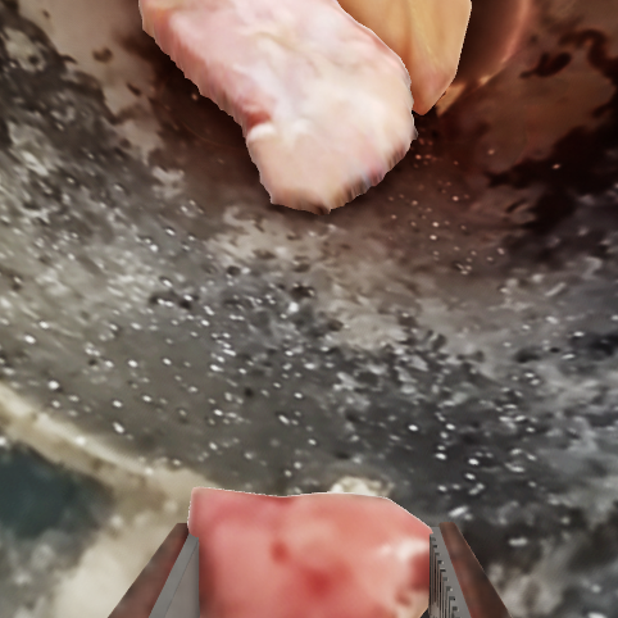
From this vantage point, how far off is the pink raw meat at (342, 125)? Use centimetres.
33

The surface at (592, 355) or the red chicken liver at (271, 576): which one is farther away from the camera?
surface at (592, 355)

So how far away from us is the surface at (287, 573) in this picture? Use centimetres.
18

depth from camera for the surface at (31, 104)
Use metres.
0.31

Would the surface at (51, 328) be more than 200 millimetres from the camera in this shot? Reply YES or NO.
YES

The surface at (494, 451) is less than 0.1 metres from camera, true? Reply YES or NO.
NO

